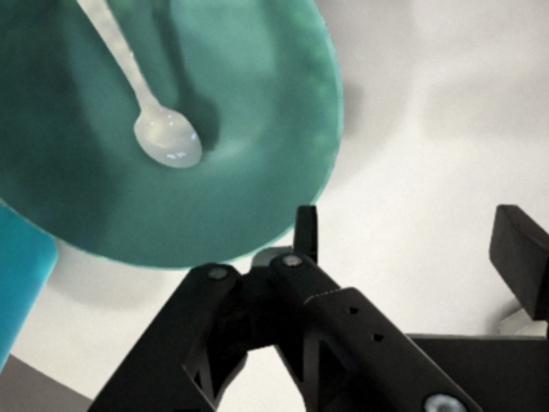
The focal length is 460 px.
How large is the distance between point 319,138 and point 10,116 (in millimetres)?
150

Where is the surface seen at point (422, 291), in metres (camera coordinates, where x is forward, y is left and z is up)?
(0.326, -0.106, -0.061)

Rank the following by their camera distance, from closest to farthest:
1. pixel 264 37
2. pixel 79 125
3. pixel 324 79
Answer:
pixel 324 79 < pixel 264 37 < pixel 79 125

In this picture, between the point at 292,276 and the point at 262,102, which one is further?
the point at 262,102

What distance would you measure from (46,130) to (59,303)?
0.572 ft

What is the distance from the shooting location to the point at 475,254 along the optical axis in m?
0.30

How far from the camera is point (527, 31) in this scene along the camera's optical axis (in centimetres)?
21.9

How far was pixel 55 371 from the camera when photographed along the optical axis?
1.384ft

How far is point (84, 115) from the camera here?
25.6 centimetres

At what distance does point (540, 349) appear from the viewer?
88 millimetres

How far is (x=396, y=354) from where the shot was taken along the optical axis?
0.254 feet

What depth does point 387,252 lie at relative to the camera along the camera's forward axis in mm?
308

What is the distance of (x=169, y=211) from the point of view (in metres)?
0.26

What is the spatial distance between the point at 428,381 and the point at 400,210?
22.4 cm

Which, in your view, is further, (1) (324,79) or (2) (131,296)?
(2) (131,296)

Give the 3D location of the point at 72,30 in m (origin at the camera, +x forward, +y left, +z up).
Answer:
(0.233, 0.100, 0.087)

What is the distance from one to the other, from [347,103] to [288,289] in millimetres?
166

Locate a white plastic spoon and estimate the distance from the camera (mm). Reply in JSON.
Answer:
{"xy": [160, 140], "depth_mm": 236}
